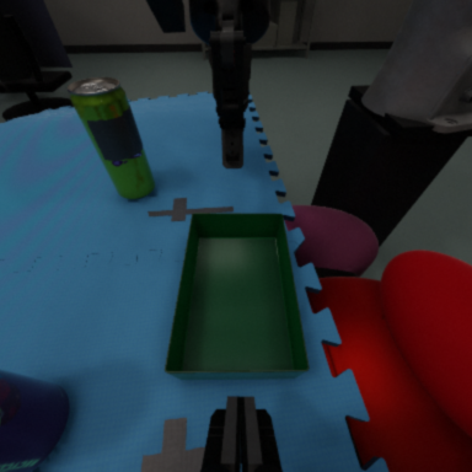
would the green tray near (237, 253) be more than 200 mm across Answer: Nope.
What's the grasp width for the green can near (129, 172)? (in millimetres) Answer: Looks like 56 mm.
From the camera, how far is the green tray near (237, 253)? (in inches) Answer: Somewhere near 11.0 in.
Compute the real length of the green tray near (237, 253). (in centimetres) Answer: 16.8 cm or so.
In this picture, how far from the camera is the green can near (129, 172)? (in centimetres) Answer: Estimated at 30.6 cm.
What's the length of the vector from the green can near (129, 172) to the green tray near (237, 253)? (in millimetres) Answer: ~184 mm
